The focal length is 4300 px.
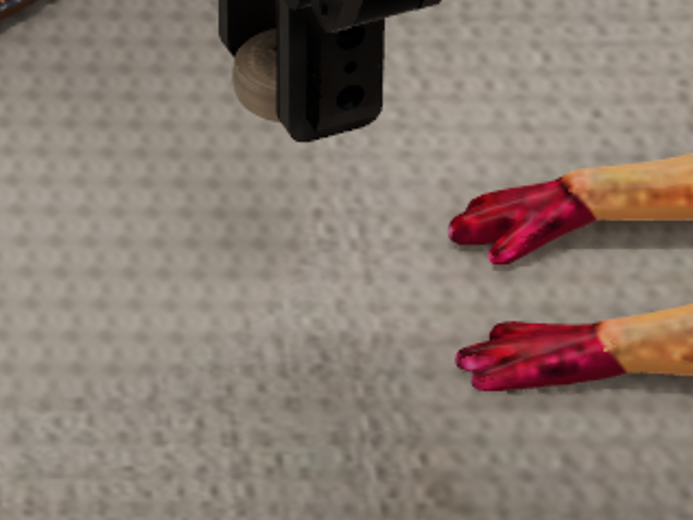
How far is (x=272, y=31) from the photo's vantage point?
936 millimetres

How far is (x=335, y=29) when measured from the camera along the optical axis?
2.851 feet

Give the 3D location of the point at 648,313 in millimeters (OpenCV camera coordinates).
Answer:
(67, 12, 951)

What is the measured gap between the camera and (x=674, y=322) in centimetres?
94.6

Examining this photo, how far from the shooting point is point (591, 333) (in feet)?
3.11

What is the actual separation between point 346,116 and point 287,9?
0.03m

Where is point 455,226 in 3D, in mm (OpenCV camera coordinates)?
(25, -8, 985)

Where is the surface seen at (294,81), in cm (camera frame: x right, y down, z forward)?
(-1.1, -3.8, 90.6)

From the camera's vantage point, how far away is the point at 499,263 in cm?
98.0

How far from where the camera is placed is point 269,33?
0.94m

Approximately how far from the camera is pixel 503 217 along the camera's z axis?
0.98 m

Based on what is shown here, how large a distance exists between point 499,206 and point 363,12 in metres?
0.13

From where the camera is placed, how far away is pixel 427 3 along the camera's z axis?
874 millimetres

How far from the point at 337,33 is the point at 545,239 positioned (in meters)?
0.11

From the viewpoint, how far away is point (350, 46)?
2.947 feet
